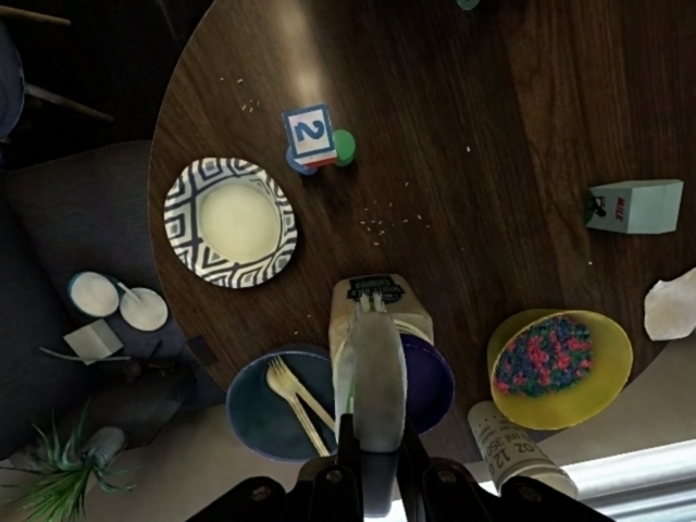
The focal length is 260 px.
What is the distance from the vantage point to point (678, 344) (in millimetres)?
1002

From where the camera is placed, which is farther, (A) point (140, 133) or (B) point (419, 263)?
(A) point (140, 133)

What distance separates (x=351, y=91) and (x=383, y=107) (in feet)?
0.13

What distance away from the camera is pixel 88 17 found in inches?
45.35

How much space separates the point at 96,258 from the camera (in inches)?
38.74

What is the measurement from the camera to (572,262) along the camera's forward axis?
14.22 inches

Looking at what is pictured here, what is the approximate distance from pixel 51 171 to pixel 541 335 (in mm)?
1500

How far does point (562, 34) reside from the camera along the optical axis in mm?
290

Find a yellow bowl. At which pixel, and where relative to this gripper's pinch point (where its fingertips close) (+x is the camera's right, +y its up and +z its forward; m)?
(605, 338), offset (0.323, -0.024, 0.229)

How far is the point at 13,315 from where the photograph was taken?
2.942 feet

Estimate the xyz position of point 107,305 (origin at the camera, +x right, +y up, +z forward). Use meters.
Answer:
(-0.919, -0.168, 1.000)

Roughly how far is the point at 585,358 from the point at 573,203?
0.701 feet

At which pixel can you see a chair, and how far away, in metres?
(10, 60), 0.780 metres

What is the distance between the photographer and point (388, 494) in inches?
4.06

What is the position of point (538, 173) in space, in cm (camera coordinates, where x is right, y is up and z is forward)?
(23.9, 11.0, 32.9)

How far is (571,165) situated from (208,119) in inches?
17.50

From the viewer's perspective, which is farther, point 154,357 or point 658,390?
point 154,357

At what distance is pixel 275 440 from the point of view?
37.0 cm

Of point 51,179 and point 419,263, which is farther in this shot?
point 51,179
